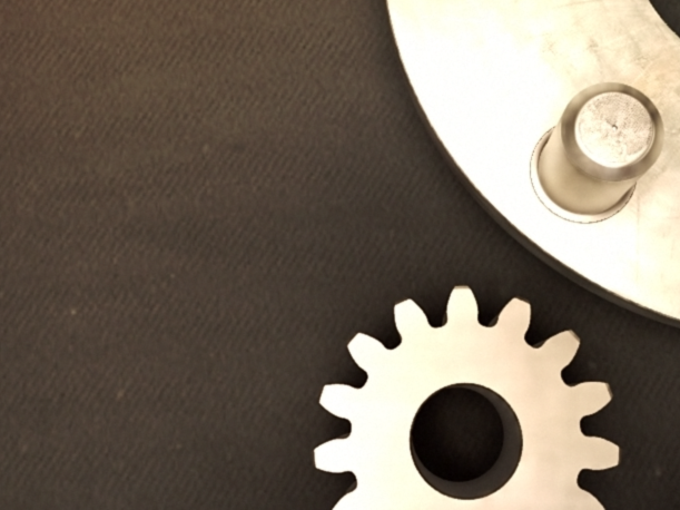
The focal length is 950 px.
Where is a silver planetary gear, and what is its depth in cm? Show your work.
Position in the image: (385, 457)
Endpoints: (317, 398), (612, 398)
Apparent size = 612 - 317 = 295 px
Real size: about 4.1 cm
Depth = focal length * real size / apparent size = 950 * 4.1 / 295 = 13.2 cm
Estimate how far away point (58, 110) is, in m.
0.17
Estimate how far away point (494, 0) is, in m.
0.16
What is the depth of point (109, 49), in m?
0.17
